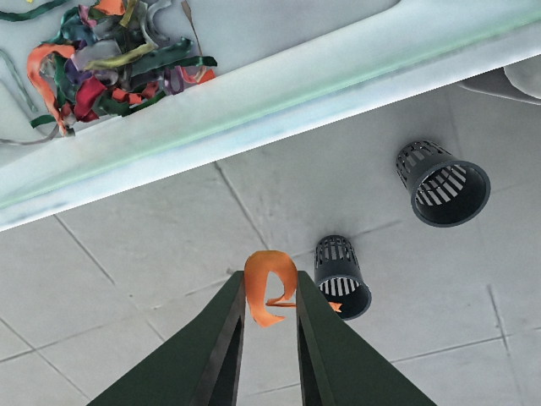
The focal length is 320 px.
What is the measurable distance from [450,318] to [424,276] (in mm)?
108

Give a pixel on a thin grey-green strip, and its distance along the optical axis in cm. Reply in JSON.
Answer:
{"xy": [6, 58], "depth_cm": 40.5}

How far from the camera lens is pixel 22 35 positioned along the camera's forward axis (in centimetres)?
39.3

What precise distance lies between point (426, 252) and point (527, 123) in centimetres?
22.0

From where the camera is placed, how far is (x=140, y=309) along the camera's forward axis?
2.067 feet

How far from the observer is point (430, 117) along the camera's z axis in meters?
0.418

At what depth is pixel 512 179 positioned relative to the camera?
445 mm

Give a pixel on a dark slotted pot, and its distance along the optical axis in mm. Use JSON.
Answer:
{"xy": [475, 196], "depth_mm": 360}

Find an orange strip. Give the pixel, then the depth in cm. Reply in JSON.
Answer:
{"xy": [257, 280], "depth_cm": 11.1}

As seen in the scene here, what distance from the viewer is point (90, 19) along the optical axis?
0.342 meters

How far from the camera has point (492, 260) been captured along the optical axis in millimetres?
505

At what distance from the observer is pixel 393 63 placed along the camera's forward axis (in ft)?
0.397

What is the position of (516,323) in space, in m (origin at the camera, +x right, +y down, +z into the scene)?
(0.425, 0.208, 0.556)

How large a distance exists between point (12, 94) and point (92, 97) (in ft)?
0.609

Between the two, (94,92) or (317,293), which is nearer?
(317,293)

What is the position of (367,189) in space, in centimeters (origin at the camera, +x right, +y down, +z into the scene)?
(14.1, -2.0, 47.1)

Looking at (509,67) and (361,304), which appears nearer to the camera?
(509,67)

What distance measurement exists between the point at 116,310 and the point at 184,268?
0.193 m

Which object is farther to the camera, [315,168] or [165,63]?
[315,168]

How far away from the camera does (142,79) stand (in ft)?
1.232
